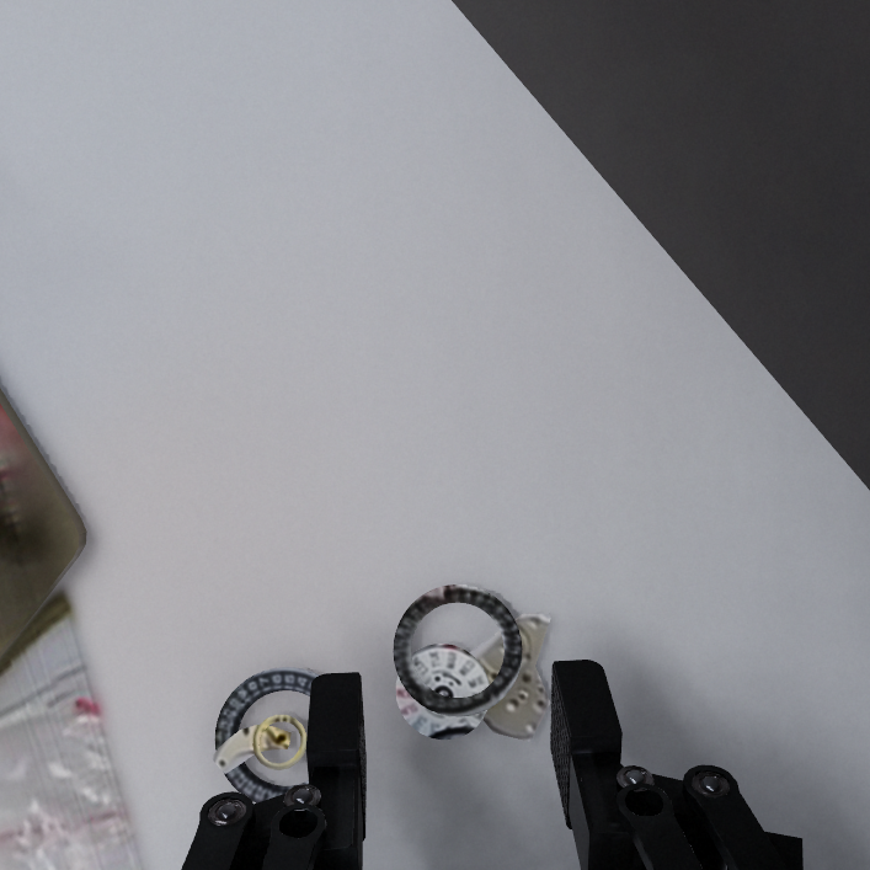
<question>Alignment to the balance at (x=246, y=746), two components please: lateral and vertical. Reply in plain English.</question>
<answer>Pointing the fingers straight at the balance at (x=246, y=746) calls for a shift of 37 millimetres left and 18 millimetres down.</answer>
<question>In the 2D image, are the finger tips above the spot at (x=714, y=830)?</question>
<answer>Yes.</answer>
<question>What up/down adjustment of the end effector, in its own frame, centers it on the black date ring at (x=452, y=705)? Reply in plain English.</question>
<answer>The up/down move of the end effector in its own frame that lines it up with the black date ring at (x=452, y=705) is 11 millimetres down.</answer>
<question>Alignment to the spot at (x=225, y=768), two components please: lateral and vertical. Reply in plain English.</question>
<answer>Pointing the fingers straight at the spot at (x=225, y=768) calls for a shift of 41 millimetres left and 21 millimetres down.</answer>
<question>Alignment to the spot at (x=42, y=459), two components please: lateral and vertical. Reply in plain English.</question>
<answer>Pointing the fingers straight at the spot at (x=42, y=459) calls for a shift of 73 millimetres left and 28 millimetres up.</answer>
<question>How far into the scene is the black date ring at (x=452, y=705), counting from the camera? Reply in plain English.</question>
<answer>The distance from the camera to the black date ring at (x=452, y=705) is 200 millimetres.</answer>
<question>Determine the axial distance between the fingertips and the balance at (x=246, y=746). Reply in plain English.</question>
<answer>Along where the gripper points, the separation between its tips and the balance at (x=246, y=746) is 17 millimetres.</answer>
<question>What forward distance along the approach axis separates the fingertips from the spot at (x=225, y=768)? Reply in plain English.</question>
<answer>For the fingertips to be even with the spot at (x=225, y=768), the arm must advance 15 millimetres.</answer>
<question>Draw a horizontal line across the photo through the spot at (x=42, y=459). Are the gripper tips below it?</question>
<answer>Yes.</answer>
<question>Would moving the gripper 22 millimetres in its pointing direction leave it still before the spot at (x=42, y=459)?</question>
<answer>yes</answer>
